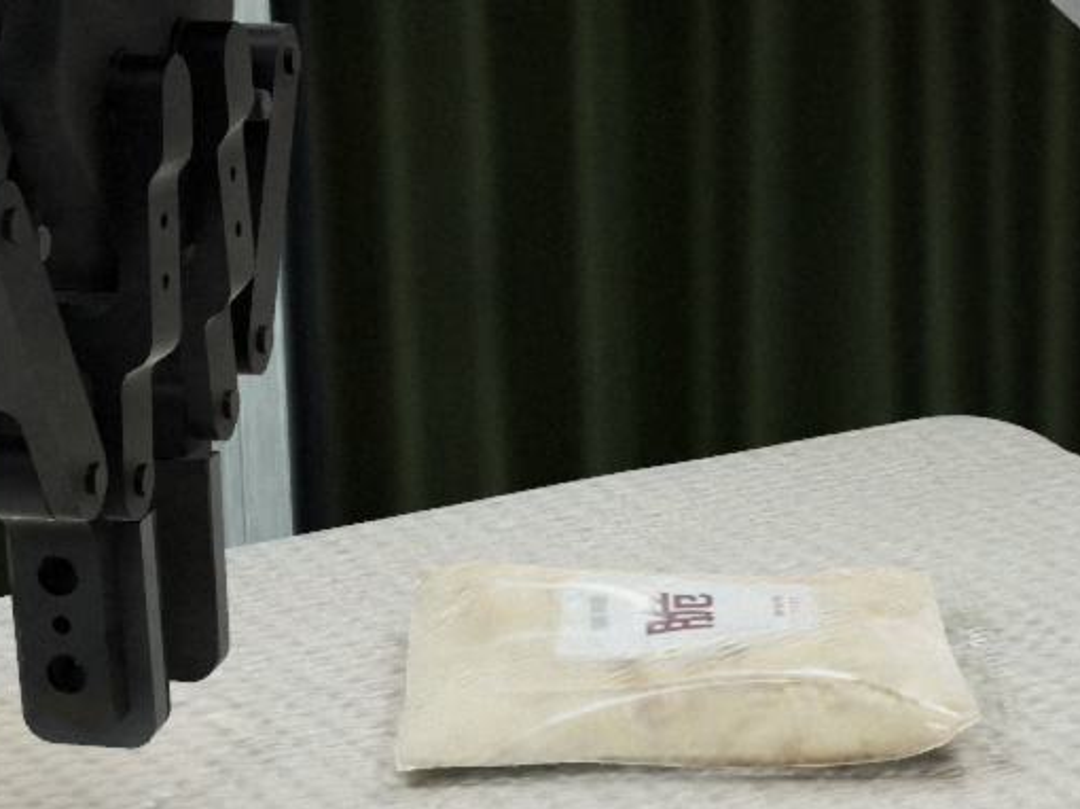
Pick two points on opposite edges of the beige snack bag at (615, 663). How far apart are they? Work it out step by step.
Real span: about 14.1 cm
Endpoints: (407, 665), (955, 661)
Apparent span = sqrt((955 - 407)^2 + (665 - 661)^2) = 548 px
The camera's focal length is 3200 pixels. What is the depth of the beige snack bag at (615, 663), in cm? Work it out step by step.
Depth = focal length * real span / apparent span = 3200 * 14.1 / 548 = 82.3 cm
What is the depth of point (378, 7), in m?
1.212
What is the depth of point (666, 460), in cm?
129.6
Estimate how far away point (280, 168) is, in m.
0.533
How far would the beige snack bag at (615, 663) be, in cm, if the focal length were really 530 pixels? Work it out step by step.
Depth = focal length * real span / apparent span = 530 * 14.1 / 548 = 13.6 cm
